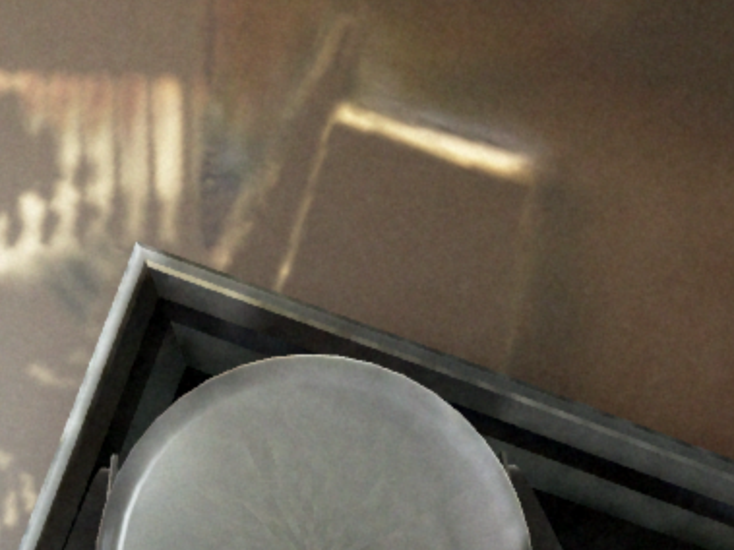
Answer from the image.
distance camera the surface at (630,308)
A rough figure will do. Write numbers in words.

eleven inches

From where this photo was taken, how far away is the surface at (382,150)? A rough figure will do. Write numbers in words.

eleven inches

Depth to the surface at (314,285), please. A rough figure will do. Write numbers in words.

ten inches

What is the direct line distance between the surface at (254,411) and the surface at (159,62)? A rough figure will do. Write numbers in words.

seven inches

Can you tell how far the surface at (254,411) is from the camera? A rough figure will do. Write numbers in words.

four inches

